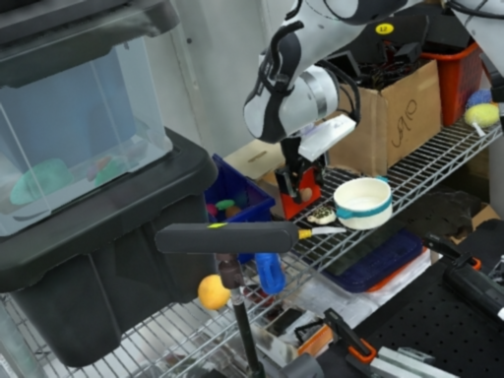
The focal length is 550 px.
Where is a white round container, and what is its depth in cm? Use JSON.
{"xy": [354, 199], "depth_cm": 128.0}
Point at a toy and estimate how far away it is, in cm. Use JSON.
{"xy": [480, 109], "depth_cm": 142.6}
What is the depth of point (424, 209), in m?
1.775
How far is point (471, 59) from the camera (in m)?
1.417
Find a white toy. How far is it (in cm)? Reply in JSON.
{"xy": [320, 218], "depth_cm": 122.7}
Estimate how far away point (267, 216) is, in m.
1.154
